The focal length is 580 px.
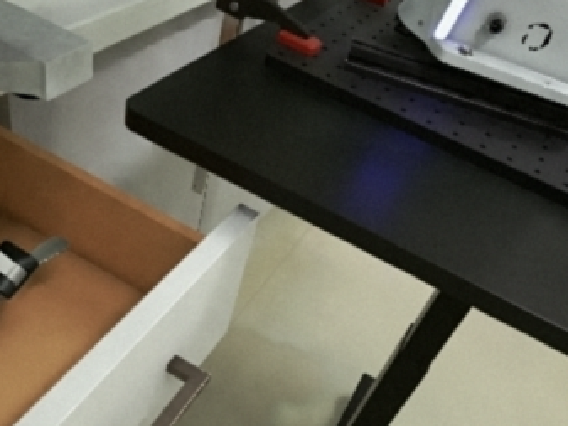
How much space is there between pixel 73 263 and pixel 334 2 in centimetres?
44.3

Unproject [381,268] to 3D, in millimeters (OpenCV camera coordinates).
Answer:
(290, 172, 1743)

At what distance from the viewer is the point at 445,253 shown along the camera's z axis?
41.9 centimetres

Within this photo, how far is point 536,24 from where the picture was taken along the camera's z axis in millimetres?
531

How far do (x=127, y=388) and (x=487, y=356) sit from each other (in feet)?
4.573

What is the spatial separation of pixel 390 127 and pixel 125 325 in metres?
0.304

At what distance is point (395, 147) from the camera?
517 mm

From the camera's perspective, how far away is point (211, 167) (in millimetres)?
453

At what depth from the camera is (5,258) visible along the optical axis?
12.57 inches

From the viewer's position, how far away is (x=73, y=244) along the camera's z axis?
0.557 metres

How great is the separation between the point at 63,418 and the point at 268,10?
16.81 inches

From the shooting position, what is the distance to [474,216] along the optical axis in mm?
465

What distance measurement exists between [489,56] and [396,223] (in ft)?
0.699

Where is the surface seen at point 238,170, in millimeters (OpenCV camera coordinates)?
(-34, -29, 443)

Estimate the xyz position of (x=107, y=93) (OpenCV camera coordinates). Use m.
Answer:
(-0.205, -0.134, 0.693)

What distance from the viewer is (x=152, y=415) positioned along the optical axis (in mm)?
462

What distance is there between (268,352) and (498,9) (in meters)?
1.028

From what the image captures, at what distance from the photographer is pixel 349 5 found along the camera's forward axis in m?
0.714
